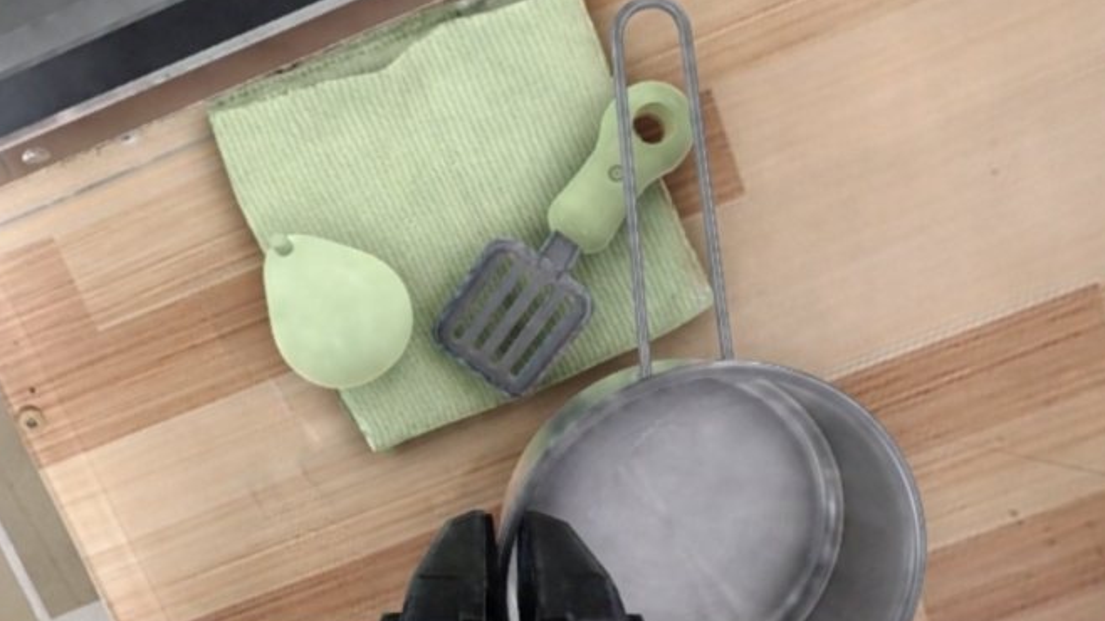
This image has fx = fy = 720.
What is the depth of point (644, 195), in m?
0.199
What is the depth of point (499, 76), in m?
0.195
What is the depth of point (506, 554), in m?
0.152
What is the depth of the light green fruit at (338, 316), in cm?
17.5
